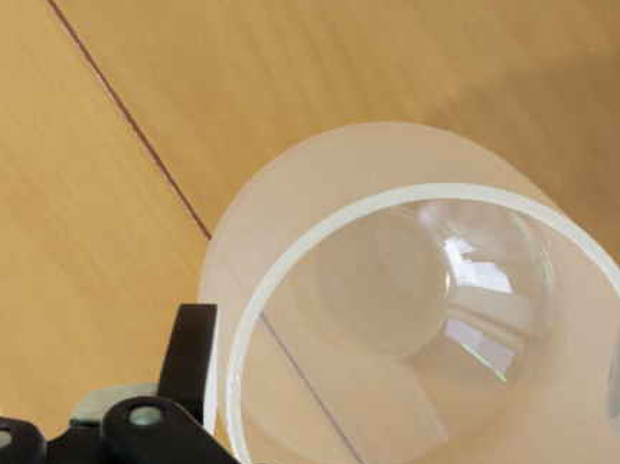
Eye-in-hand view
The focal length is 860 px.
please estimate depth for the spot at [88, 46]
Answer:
247mm.
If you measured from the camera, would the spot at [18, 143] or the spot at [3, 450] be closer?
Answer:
The spot at [3, 450].
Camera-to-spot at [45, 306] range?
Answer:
252mm.
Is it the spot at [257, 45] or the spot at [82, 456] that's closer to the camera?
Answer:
The spot at [82, 456].
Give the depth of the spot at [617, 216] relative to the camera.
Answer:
257mm.
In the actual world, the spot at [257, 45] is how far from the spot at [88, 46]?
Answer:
48mm.
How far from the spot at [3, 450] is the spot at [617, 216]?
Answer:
201mm.
